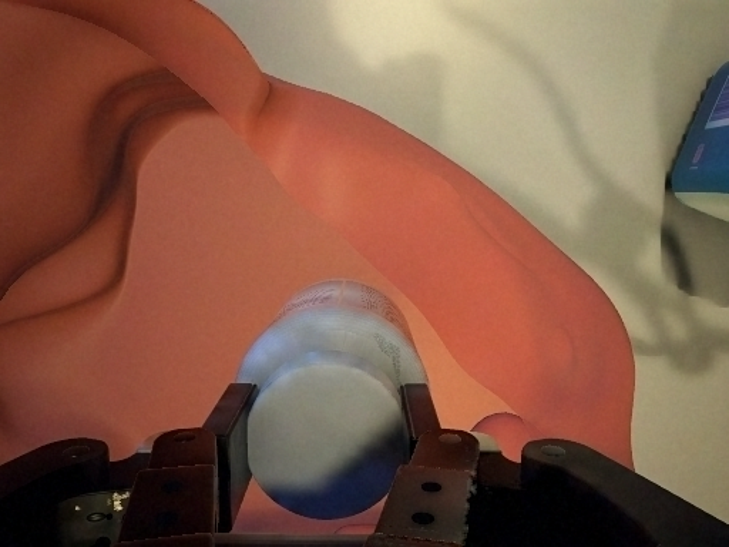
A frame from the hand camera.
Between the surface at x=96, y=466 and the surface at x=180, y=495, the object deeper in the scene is the surface at x=96, y=466.
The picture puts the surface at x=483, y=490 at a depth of 0.114 metres.
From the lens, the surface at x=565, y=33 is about 0.245 metres away.
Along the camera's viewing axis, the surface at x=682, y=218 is 0.255 metres out.
